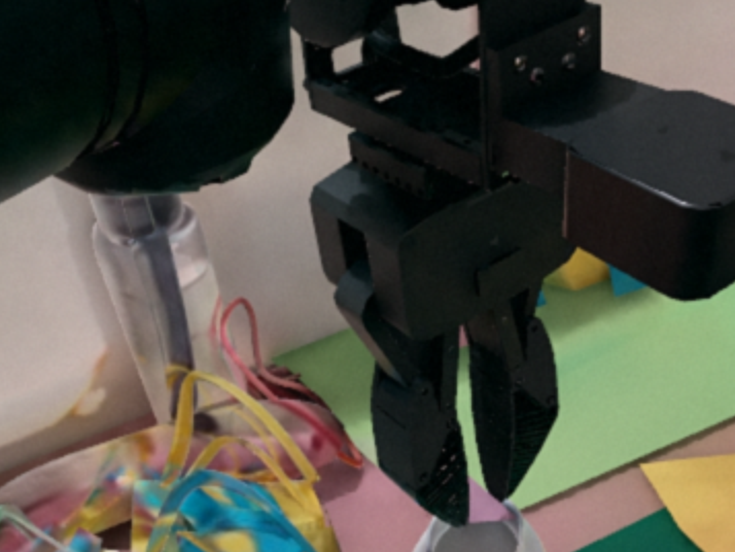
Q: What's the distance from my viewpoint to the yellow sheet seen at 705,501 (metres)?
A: 0.578
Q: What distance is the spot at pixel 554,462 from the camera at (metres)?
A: 0.619
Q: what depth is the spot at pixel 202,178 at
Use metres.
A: 0.260
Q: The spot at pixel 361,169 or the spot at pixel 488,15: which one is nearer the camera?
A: spot at pixel 488,15
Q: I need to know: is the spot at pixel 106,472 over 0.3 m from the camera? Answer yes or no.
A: yes
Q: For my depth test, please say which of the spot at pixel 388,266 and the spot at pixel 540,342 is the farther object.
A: spot at pixel 540,342
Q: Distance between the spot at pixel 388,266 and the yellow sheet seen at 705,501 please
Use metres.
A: 0.334
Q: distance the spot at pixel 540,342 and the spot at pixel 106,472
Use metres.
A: 0.312
